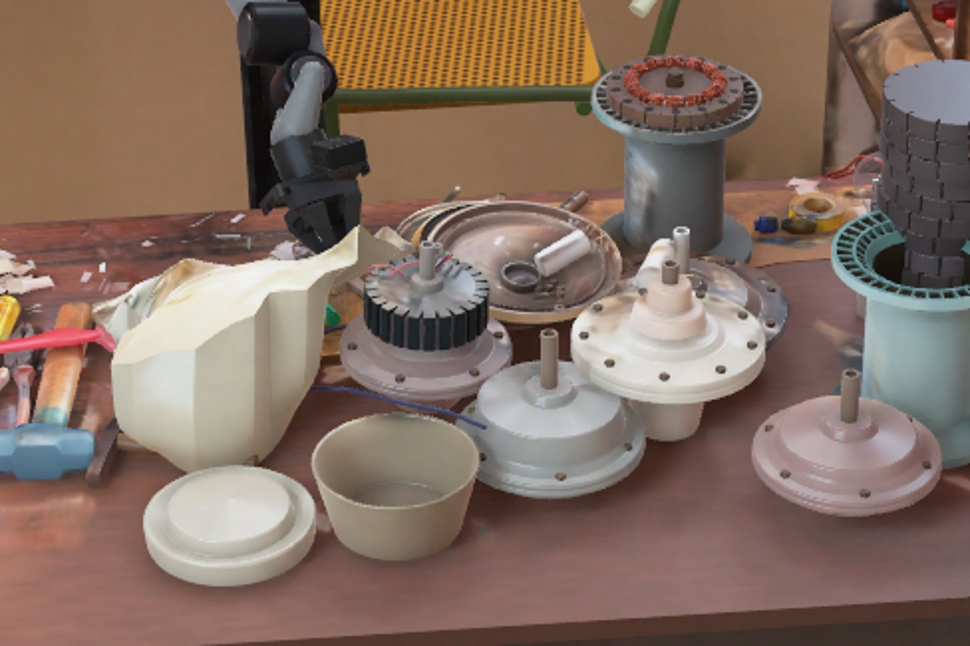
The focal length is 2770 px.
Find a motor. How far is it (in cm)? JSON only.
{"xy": [432, 364], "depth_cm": 247.0}
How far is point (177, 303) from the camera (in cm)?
245.7
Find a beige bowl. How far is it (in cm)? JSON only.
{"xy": [420, 511], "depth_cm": 228.8}
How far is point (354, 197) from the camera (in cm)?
271.1
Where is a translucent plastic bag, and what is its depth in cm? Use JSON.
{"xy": [235, 380], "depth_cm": 241.2}
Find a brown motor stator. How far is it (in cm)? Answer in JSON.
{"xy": [720, 96], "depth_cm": 264.0}
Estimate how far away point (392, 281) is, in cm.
249.7
